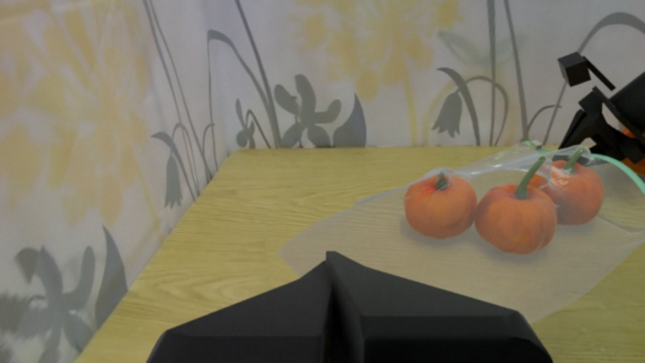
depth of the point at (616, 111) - 0.526 m.
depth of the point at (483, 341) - 0.047 m.
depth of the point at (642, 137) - 0.521 m.
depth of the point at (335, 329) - 0.110 m.
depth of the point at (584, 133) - 0.565 m.
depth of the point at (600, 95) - 0.577 m.
